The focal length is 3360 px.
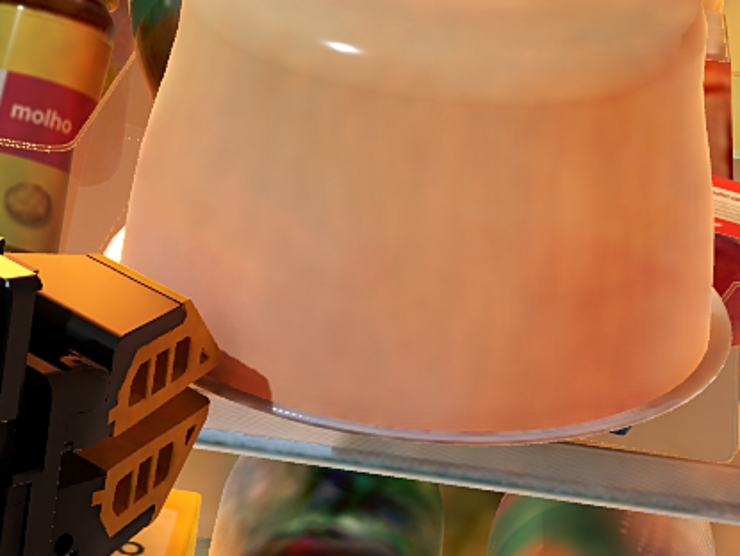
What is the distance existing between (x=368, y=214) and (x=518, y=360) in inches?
2.09

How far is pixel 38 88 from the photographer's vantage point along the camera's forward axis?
3.459 ft

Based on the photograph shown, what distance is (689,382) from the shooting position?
0.879 m

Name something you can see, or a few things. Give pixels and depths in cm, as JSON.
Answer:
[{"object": "peach-pink rounded container", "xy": [525, 171], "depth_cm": 82.4}, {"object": "plate", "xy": [723, 335], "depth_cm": 90.8}]

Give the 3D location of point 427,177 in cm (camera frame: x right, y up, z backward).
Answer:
(1.4, 2.5, -82.2)

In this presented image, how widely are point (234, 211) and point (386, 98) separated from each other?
0.052 meters

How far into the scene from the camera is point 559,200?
830 millimetres

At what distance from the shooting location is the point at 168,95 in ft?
2.859

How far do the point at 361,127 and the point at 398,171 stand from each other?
0.014 meters

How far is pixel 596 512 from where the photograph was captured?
1280mm

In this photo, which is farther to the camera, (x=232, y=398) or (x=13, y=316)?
(x=232, y=398)

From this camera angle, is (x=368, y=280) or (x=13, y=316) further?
(x=368, y=280)

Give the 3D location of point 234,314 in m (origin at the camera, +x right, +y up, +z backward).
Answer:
(-0.034, -0.009, -0.845)

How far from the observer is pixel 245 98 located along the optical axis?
837 mm

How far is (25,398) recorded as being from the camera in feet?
2.563

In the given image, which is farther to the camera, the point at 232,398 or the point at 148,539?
the point at 148,539

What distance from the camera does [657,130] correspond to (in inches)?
33.29

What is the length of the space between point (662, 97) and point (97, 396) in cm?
16.7
